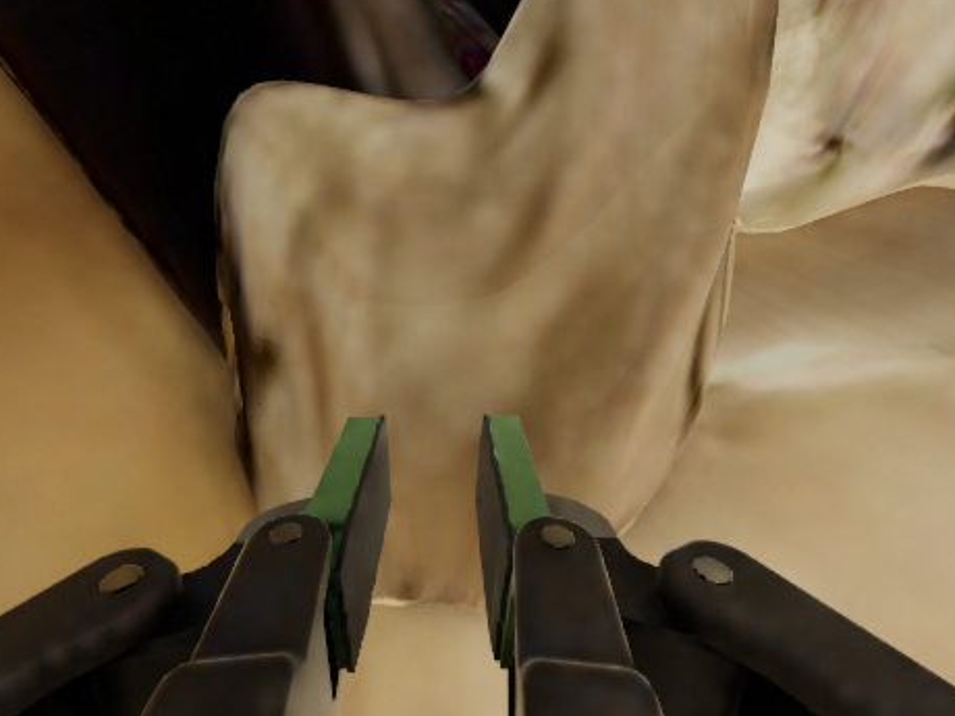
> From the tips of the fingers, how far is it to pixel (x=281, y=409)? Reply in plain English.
Pixel (x=281, y=409) is located 117 mm from the end effector's fingertips.
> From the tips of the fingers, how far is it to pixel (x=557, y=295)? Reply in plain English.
Pixel (x=557, y=295) is located 55 mm from the end effector's fingertips.
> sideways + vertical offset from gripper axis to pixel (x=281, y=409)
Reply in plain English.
The in-plane displacement from the gripper axis to pixel (x=281, y=409) amounts to 72 mm left and 27 mm down.
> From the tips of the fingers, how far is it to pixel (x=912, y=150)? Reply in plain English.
Pixel (x=912, y=150) is located 201 mm from the end effector's fingertips.
